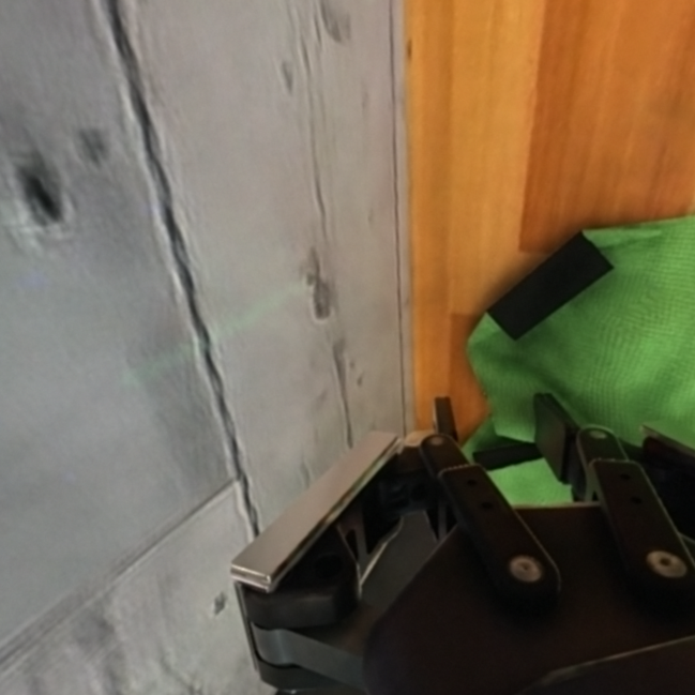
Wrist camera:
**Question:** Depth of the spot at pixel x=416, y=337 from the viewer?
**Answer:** approx. 201 mm

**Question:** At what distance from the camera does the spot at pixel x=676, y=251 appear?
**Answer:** approx. 124 mm

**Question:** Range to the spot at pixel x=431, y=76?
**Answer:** approx. 156 mm

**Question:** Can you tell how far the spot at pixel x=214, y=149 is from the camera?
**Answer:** approx. 95 mm

